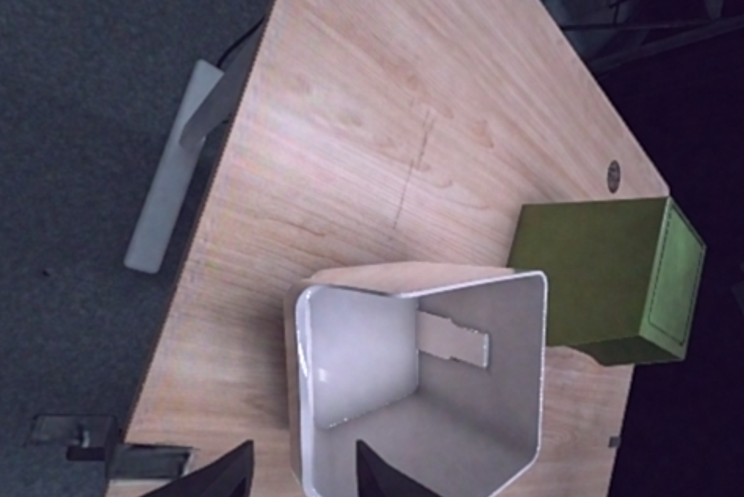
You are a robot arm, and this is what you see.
Hey, is the green plastic box at pixel [594, 281] within 200 mm of your fingertips right now? Yes or no? Answer: no
Could you tell me the side and height adjustment to line the gripper up with pixel [231, 265]? Answer: left by 54 mm, up by 69 mm
Is pixel [267, 369] within a radius of 230 mm around the gripper fingertips? Yes or no? Answer: yes
Estimate the straight-line distance from the gripper tips to pixel [384, 328]. Answer: 162 mm
